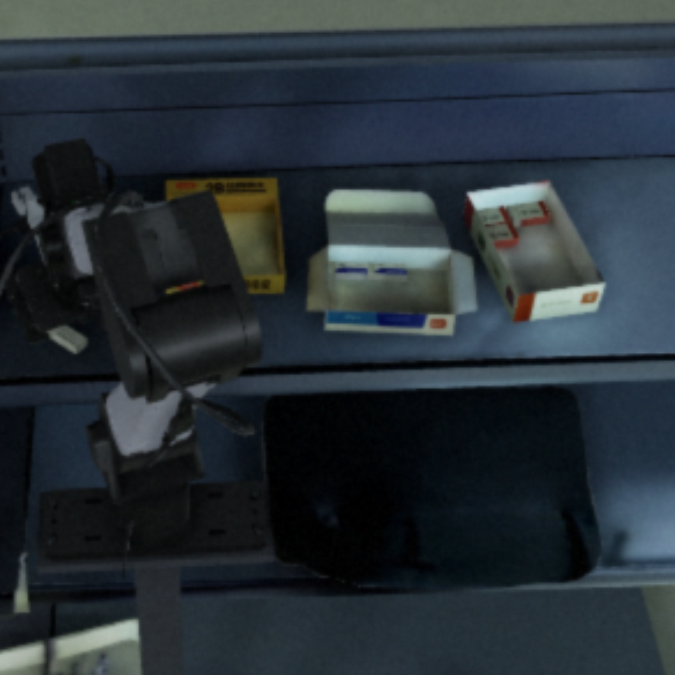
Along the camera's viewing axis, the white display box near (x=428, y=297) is 1.5 meters out.
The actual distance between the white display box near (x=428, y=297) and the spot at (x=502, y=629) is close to 0.8 meters.
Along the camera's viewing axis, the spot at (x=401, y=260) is 1.5 meters out.
